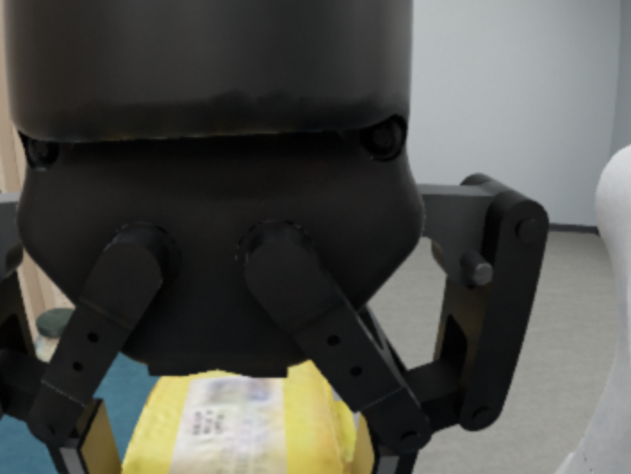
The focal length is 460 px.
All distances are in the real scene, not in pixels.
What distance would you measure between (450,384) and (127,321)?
0.078 metres

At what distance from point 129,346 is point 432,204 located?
7.0 centimetres

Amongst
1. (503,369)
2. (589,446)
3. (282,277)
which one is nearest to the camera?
(282,277)

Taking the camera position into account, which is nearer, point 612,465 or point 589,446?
point 612,465

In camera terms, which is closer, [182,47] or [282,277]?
[182,47]

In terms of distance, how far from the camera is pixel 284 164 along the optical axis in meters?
0.079

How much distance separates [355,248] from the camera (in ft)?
0.281

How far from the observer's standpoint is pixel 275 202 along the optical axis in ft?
0.266

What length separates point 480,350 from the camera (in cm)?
9.5

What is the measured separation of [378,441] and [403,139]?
75mm

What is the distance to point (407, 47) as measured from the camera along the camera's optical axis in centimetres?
6.7

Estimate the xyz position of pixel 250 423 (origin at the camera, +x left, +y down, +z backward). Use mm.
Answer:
(22, 65, -148)

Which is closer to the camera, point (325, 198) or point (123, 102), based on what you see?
point (123, 102)

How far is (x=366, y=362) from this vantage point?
87mm

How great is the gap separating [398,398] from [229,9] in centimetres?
8.5

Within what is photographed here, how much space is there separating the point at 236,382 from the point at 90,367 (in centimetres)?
9.4

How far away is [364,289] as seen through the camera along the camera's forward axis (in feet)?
0.292

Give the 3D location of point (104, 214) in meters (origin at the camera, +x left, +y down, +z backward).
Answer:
(0.039, -0.005, -0.078)

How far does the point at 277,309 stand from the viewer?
0.079 metres

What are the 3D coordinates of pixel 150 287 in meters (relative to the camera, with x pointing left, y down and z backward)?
(0.029, 0.008, -0.075)

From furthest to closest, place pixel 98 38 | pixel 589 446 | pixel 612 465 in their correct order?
pixel 589 446
pixel 612 465
pixel 98 38

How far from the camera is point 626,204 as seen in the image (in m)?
0.282

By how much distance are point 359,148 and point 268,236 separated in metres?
0.022
